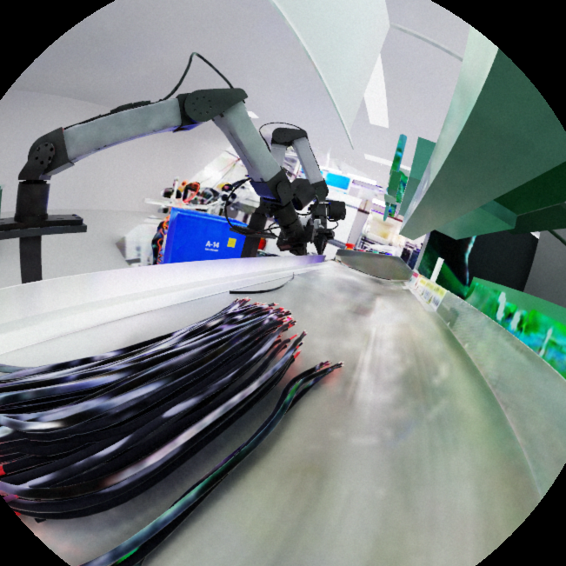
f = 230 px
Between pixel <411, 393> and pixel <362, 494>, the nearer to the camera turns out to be pixel <362, 494>.
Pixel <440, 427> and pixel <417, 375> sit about 6 cm from each other.
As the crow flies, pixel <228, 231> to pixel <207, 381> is 144 cm.
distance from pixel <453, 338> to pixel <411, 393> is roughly 13 cm
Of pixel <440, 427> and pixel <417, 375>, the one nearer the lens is pixel <440, 427>.
